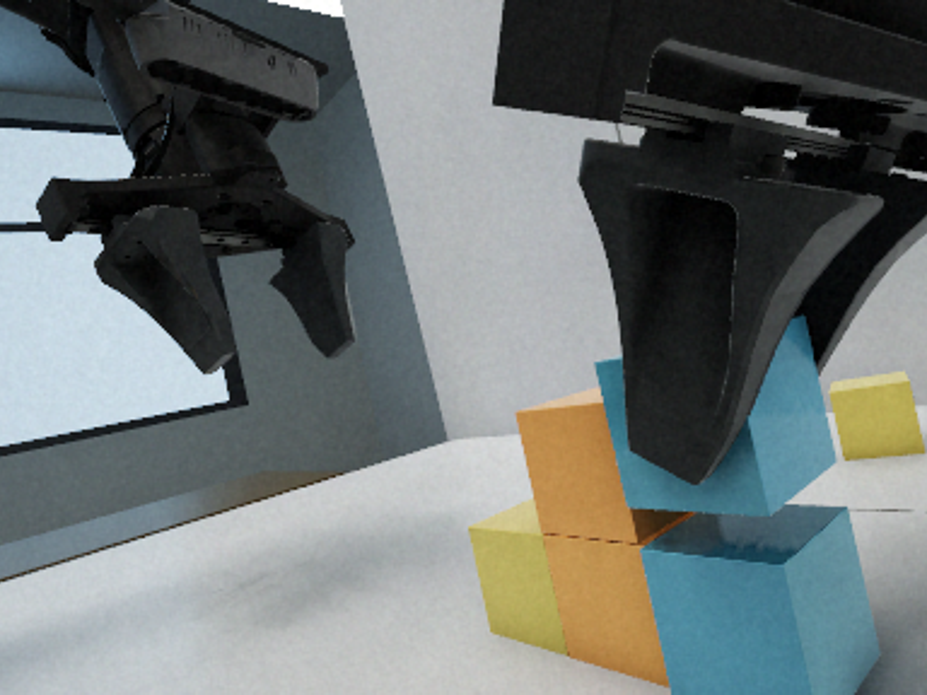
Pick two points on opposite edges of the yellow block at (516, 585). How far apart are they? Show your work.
Real size ≈ 4.5 cm
Opposite edges: (500, 511), (529, 643)
Size in the image = √((529 − 500)² + (643 − 511)²) = 135 px
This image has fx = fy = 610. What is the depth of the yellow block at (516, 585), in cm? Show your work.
Distance = focal length × real size ÷ size in the image = 610 × 4.5 ÷ 135 = 20.3 cm
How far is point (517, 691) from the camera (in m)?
0.18
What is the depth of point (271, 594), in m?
0.33
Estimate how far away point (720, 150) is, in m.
0.10
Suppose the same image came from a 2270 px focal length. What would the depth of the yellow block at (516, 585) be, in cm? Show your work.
Distance = focal length × real size ÷ size in the image = 2270 × 4.5 ÷ 135 = 75.7 cm
